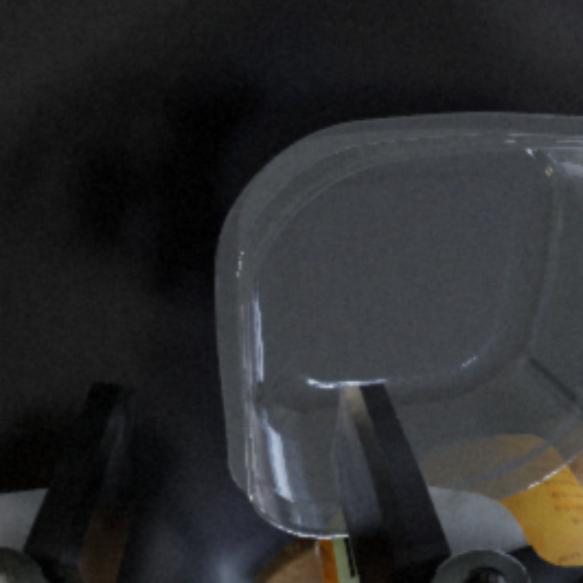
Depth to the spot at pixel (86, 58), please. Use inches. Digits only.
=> 3.2
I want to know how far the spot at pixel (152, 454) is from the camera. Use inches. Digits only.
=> 5.4
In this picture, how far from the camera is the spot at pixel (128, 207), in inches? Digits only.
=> 3.9
